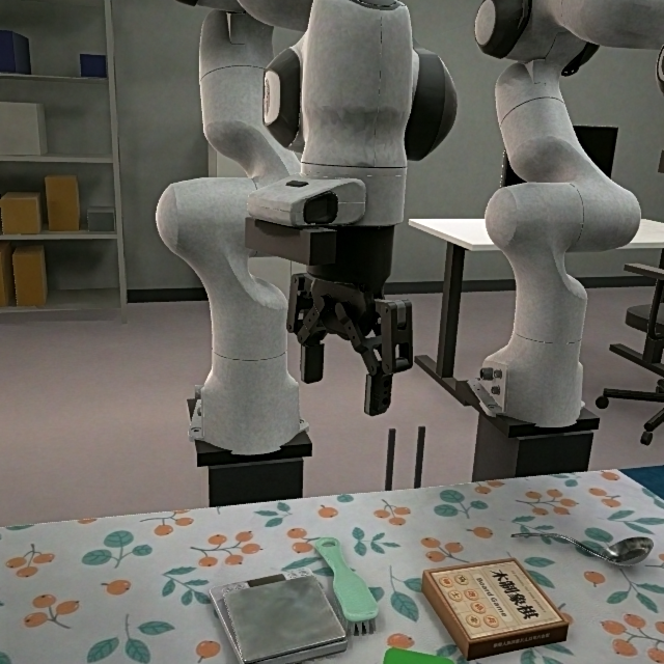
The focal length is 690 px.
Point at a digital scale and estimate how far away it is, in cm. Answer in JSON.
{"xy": [261, 623], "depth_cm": 66.1}
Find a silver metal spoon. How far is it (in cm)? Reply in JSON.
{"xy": [624, 550], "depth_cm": 80.9}
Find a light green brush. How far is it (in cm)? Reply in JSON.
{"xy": [356, 598], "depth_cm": 69.3}
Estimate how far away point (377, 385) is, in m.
0.582
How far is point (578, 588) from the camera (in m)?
0.757
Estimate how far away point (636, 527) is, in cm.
87.8
